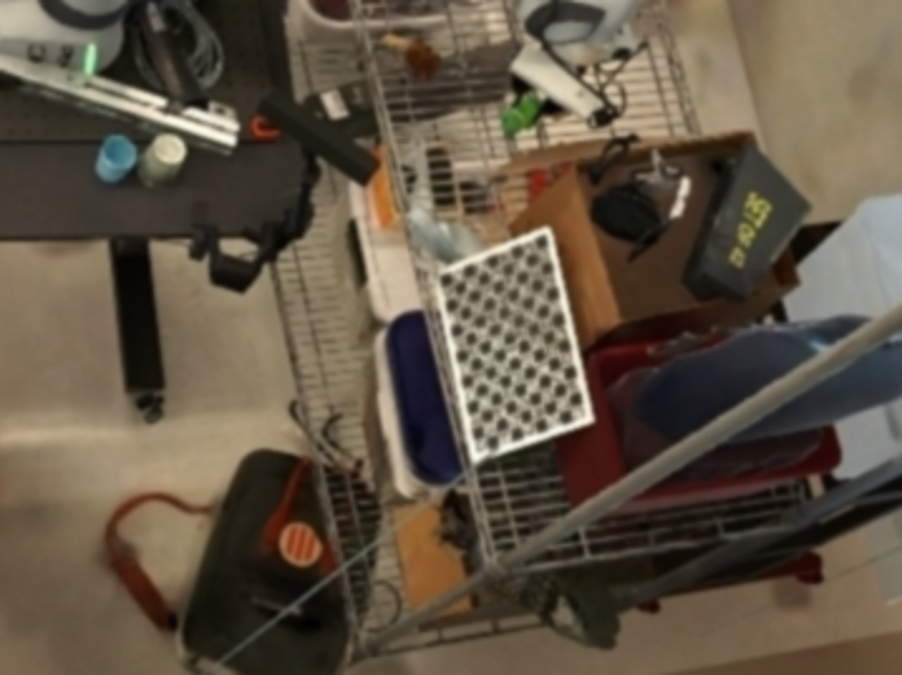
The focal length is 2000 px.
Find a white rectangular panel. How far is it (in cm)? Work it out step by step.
Pixel: (510, 280)
Endpoints: (491, 249), (534, 442)
Apparent size = √((534 - 491)² + (442 - 249)²) = 198 px
Physical size ≈ 29.6 cm
Depth = focal length × physical size / apparent size = 2000 × 29.6 / 198 = 299.0 cm
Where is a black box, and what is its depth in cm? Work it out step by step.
Pixel: (757, 212)
Endpoints: (691, 294), (780, 171)
Apparent size = √((780 - 691)² + (294 - 171)²) = 152 px
Physical size ≈ 22.5 cm
Depth = focal length × physical size / apparent size = 2000 × 22.5 / 152 = 296.1 cm
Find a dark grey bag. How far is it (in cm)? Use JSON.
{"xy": [260, 502], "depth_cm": 348.2}
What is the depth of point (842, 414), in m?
2.668
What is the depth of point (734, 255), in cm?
282.5
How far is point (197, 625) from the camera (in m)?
3.392
